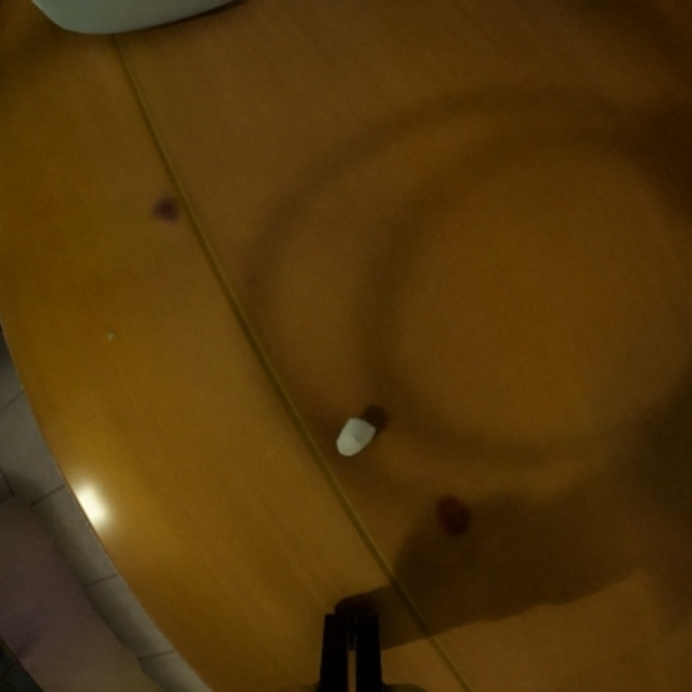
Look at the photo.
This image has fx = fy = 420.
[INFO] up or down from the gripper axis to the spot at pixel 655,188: up
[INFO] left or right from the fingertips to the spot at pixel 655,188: right
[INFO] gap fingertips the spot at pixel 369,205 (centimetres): 13.0
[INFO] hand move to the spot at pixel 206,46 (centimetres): left by 5.1, then up by 19.1, then forward by 3.9
